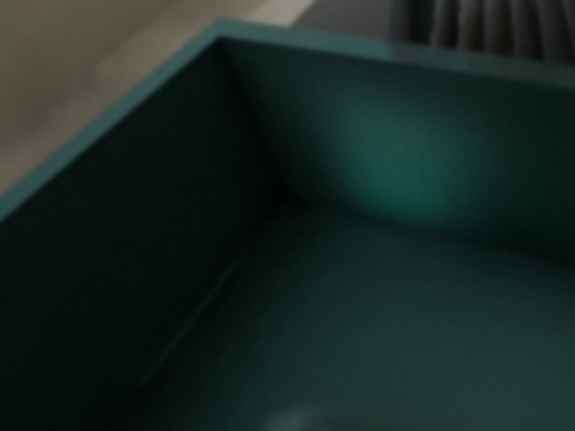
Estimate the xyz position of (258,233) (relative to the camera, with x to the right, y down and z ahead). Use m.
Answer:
(-0.011, 0.007, 0.330)

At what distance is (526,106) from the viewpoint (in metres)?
0.190

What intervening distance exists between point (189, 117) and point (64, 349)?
100mm

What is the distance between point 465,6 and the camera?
0.382 meters

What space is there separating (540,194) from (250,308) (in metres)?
0.155

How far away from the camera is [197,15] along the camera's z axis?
2053 millimetres

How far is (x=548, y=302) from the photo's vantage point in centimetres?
25.1

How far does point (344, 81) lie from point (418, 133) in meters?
0.040

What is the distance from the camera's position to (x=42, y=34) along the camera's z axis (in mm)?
1826

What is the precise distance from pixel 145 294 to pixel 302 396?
3.24 inches

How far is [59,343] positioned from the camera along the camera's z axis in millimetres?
253

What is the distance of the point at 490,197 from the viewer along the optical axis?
0.245m

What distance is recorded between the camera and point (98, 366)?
0.894 ft

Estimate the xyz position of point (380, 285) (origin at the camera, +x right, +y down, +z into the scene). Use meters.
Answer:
(0.049, 0.033, 0.287)

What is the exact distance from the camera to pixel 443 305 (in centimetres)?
26.9

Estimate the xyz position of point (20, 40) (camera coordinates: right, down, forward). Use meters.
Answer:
(-0.746, -0.536, 1.785)
